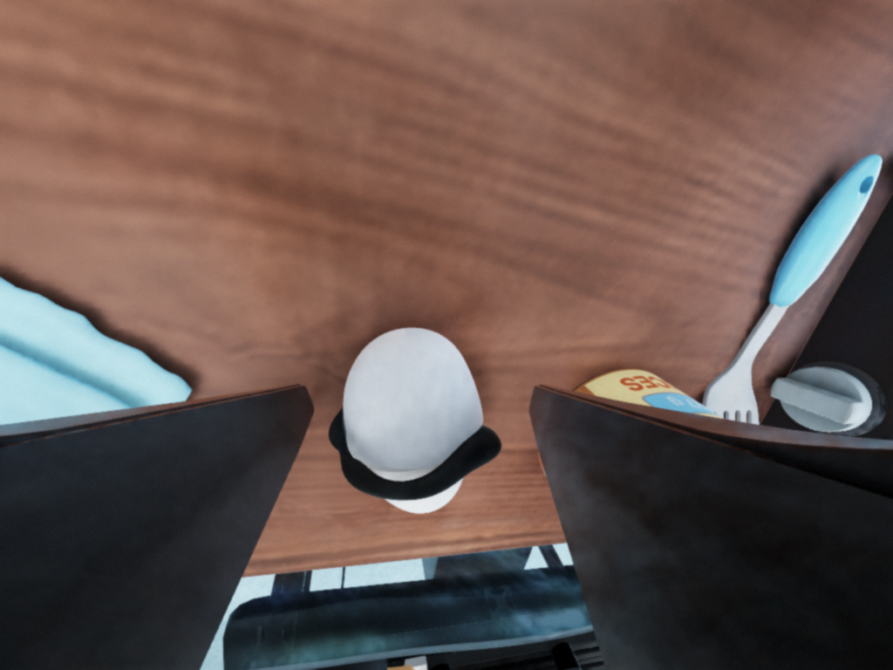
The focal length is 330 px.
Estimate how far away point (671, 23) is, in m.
0.089
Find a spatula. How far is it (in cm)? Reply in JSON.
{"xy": [808, 265], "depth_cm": 12.2}
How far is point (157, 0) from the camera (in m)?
0.066
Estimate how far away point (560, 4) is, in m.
0.082
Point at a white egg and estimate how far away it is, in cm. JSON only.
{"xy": [426, 389], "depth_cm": 7.6}
